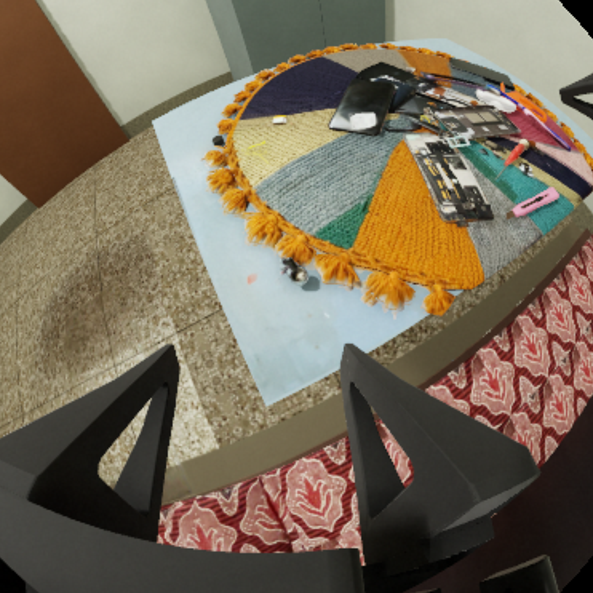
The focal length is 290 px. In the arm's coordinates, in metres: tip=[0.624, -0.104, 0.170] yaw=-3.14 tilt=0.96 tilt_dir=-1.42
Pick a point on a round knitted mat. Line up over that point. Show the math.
Round knitted mat: pixel (357, 203)
Where the gripper would land: (295, 386)
Gap right in the image ≈ 0.073 m
Gap up in the image ≈ 0.173 m
Image right, in the arm's axes = (cos(yaw), sin(yaw)) = (cos(-3.14), sin(-3.14)) = (-1.000, -0.002)
Image up, in the arm's axes = (-sin(yaw), cos(yaw)) = (0.002, -1.000)
Move = gap right × image right + gap up × image up = 0.073 × (-1.000, -0.002) + 0.173 × (0.002, -1.000) = (-0.073, -0.173) m
Goal = tip + move = (0.624, -0.104) + (-0.073, -0.173) = (0.551, -0.277) m
Length of the move = √((-0.073)² + (-0.173)²) = 0.188 m
Lined up already (within 0.02 m)? 0.188 ≥ 0.02, so no
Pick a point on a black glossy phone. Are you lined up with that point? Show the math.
Black glossy phone: pixel (363, 119)
Where the gripper would land: (295, 386)
Gap right in the image ≈ 0.112 m
Gap up in the image ≈ 0.316 m
Image right, in the arm's axes = (cos(yaw), sin(yaw)) = (cos(-3.14), sin(-3.14)) = (-1.000, -0.002)
Image up, in the arm's axes = (-sin(yaw), cos(yaw)) = (0.002, -1.000)
Move = gap right × image right + gap up × image up = 0.112 × (-1.000, -0.002) + 0.316 × (0.002, -1.000) = (-0.111, -0.316) m
Goal = tip + move = (0.624, -0.104) + (-0.111, -0.316) = (0.513, -0.420) m
Length of the move = √((-0.111)² + (-0.316)²) = 0.335 m
Lined up (within 0.02 m)? 0.335 ≥ 0.02, so no
